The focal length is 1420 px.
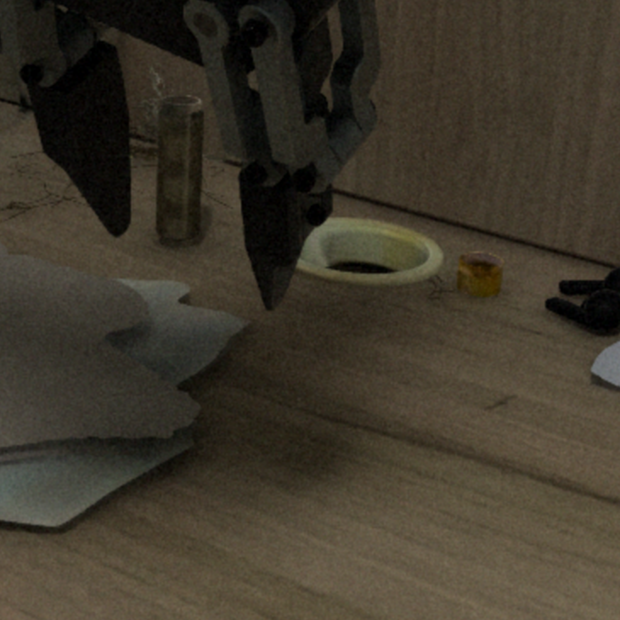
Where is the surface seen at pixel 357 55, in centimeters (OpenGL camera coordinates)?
(1.0, 5.5, -30.6)

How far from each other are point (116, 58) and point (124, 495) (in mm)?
130

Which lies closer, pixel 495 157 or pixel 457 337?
pixel 457 337

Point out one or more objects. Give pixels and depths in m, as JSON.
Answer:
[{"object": "khaki thread spool", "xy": [186, 209], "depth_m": 0.586}, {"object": "cream ring", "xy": [400, 264], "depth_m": 0.629}]

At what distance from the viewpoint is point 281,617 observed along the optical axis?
0.362 m

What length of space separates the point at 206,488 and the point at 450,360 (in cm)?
12.7

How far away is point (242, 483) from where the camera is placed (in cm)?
42.2

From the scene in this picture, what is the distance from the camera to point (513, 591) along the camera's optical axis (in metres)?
0.378

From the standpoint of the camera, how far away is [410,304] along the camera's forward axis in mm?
555

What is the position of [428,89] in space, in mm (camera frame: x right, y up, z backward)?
(53, 99, -632)

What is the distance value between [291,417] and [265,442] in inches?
0.77

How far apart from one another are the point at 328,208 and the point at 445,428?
0.138 meters

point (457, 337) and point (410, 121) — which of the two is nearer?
point (457, 337)

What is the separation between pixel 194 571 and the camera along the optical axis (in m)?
0.378

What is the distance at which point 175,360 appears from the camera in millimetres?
483

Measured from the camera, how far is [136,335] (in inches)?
19.58

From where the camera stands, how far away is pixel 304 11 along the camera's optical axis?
0.881ft
